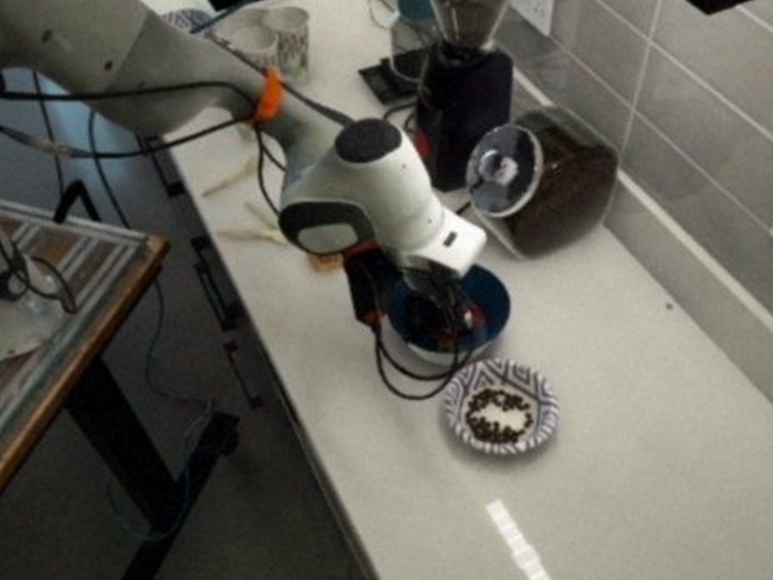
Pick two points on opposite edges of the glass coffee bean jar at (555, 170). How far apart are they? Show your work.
True size ≈ 21.8 cm
Endpoints: (518, 257), (579, 118)
Size in the image = sqrt((579 - 518)^2 + (257 - 118)^2) = 152 px
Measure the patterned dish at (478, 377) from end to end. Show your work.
True size ≈ 14.9 cm
Endpoints: (445, 405), (558, 405)
Size in the image = 558 - 445 = 113 px
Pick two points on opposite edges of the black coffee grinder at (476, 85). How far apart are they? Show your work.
True size ≈ 14.7 cm
Endpoints: (420, 82), (512, 87)
Size in the image = sqrt((512 - 420)^2 + (87 - 82)^2) = 92 px
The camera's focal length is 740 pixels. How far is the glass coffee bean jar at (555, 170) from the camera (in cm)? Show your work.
Depth = focal length * true size / size in the image = 740 * 21.8 / 152 = 106.1 cm
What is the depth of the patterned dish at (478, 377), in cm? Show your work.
Depth = focal length * true size / size in the image = 740 * 14.9 / 113 = 97.6 cm
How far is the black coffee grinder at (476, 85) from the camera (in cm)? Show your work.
Depth = focal length * true size / size in the image = 740 * 14.7 / 92 = 118.2 cm
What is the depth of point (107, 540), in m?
1.876
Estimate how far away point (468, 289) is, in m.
1.107
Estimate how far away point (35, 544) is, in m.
1.876
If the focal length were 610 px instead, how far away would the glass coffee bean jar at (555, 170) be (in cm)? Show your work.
Depth = focal length * true size / size in the image = 610 * 21.8 / 152 = 87.5 cm
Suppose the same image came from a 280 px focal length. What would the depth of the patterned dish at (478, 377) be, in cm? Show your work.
Depth = focal length * true size / size in the image = 280 * 14.9 / 113 = 36.9 cm
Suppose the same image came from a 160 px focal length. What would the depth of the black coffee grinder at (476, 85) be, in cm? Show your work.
Depth = focal length * true size / size in the image = 160 * 14.7 / 92 = 25.6 cm
